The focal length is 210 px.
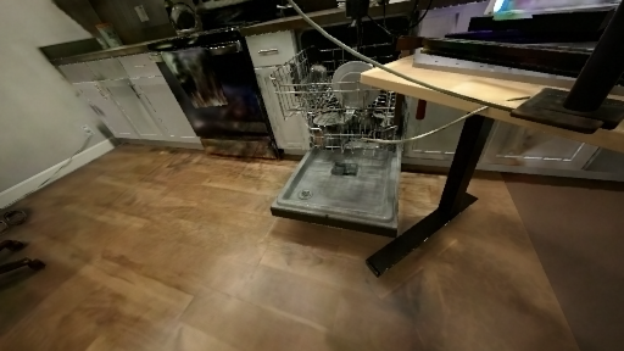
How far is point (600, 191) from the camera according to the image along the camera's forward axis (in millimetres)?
1091

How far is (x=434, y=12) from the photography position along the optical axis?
888 millimetres

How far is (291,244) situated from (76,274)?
1219 millimetres

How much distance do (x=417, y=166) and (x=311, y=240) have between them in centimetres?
89.5

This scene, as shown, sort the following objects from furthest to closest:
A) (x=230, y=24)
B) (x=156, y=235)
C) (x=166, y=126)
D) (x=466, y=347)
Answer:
(x=166, y=126), (x=230, y=24), (x=156, y=235), (x=466, y=347)

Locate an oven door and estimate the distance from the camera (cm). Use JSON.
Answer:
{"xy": [221, 99], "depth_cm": 145.3}

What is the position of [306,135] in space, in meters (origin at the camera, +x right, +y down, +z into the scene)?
(-0.039, -0.283, 1.513)

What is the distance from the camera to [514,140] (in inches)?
43.04

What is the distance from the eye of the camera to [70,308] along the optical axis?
3.370 ft

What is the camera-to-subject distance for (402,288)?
88.0 cm

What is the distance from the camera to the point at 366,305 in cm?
85.2

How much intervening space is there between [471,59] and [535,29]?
13.4cm

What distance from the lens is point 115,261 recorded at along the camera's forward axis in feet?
3.964

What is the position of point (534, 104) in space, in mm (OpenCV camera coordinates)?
(267, -86, 255)

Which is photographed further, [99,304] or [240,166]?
[240,166]

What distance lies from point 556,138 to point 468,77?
3.700ft

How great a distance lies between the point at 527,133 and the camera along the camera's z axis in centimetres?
105.4

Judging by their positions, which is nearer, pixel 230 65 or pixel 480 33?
pixel 480 33

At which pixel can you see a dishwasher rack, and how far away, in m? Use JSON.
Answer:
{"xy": [294, 71], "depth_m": 1.036}
